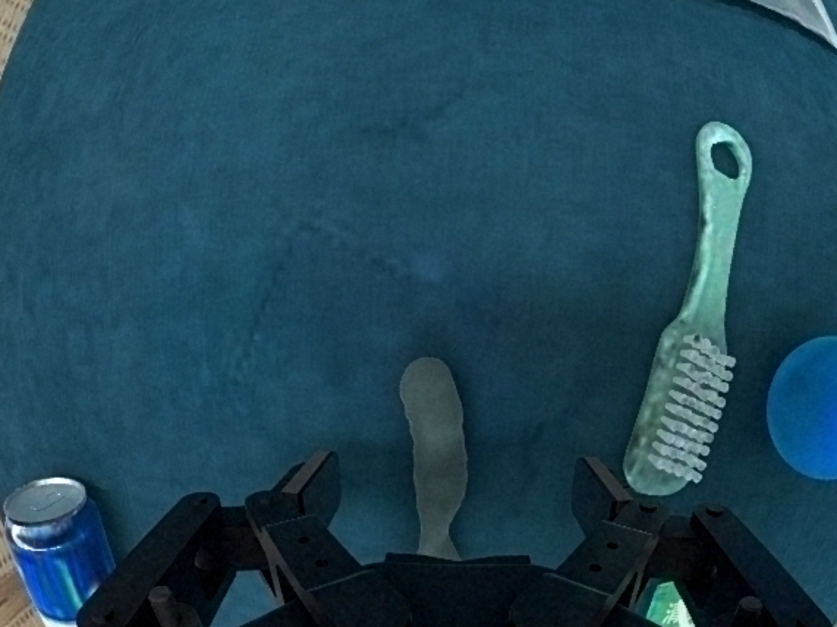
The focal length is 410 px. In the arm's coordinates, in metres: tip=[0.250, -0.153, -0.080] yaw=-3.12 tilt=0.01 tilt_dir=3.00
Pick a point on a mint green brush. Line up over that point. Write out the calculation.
Mint green brush: pixel (673, 378)
Going straight down, the gripper lands at: (456, 462)
Gap right in the image ≈ 0.086 m
Gap up in the image ≈ 0.036 m
Image right, in the arm's axes = (cos(yaw), sin(yaw)) = (cos(-3.12), sin(-3.12)) = (-1.000, -0.022)
Image up, in the arm's axes = (-sin(yaw), cos(yaw)) = (0.022, -1.000)
Move = gap right * image right + gap up * image up = 0.086 * (-1.000, -0.022) + 0.036 * (0.022, -1.000) = (-0.085, -0.038) m
Goal = tip + move = (0.250, -0.153) + (-0.085, -0.038) = (0.165, -0.191) m
Length of the move = sqrt((-0.085)^2 + (-0.038)^2) = 0.093 m
Lined up before moving (within 0.02 m)? 0.093 >= 0.02, so no
